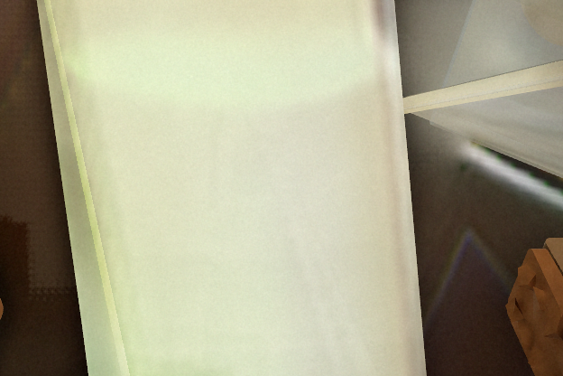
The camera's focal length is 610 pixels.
(1) Which side of the fingers is pixel column 132, row 177 on, and how far over?
Solution: That's 1.6cm left.
(2) Suppose you drive the end effector forward by 3cm. Would you still come up short of pixel column 459, row 323? Yes or no?
Solution: No.
(3) Which direction, left or right, aligns the end effector with pixel column 459, row 323?
Solution: Going by the photo, right.
(4) My fingers vs pixel column 70, row 206: how far apart, left to right?
Solution: 2.7cm left, roughly.
